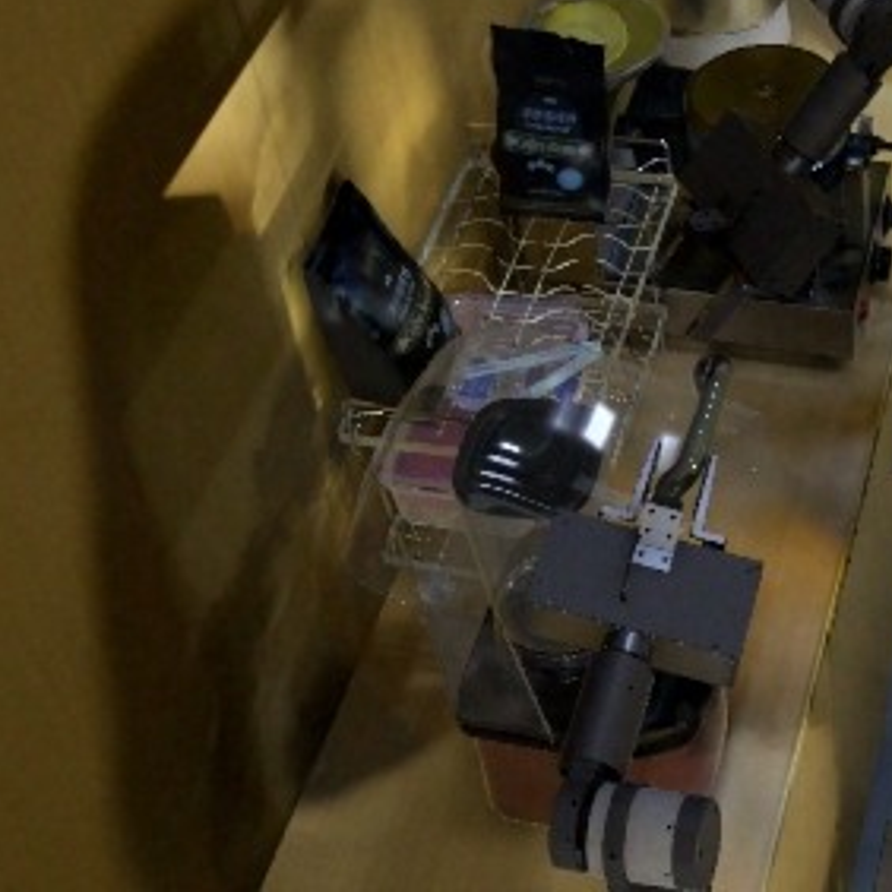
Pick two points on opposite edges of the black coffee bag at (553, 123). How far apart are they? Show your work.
True size ≈ 11.9 cm
Edge pixels: (497, 122), (610, 125)
Apparent size = √((610 - 497)² + (125 - 122)²) = 113 px
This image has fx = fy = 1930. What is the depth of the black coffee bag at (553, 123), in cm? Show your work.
Distance from the camera = focal length × true size / apparent size = 1930 × 11.9 / 113 = 203.2 cm
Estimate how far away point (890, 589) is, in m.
2.494
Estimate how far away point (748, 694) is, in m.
1.923
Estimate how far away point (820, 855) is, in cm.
216.3
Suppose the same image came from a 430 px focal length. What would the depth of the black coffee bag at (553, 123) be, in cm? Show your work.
Distance from the camera = focal length × true size / apparent size = 430 × 11.9 / 113 = 45.3 cm
